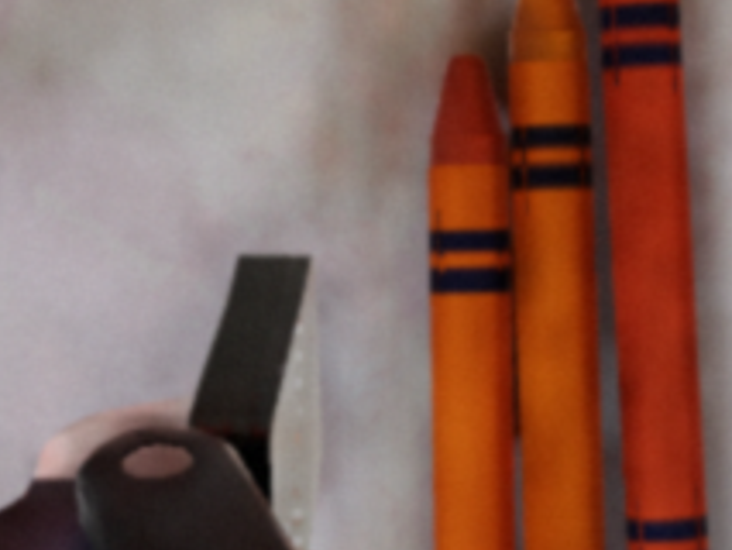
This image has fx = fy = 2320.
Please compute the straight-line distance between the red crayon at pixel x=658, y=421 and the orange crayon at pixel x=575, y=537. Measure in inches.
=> It's about 0.5in.
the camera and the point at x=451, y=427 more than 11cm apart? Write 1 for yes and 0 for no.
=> 1
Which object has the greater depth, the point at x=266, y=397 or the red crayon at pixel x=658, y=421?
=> The red crayon at pixel x=658, y=421, it's more distant.
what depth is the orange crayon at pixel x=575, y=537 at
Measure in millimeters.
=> Approximately 222mm.
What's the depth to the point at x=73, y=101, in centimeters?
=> Approximately 23.3cm.
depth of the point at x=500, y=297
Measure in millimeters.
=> Around 223mm.
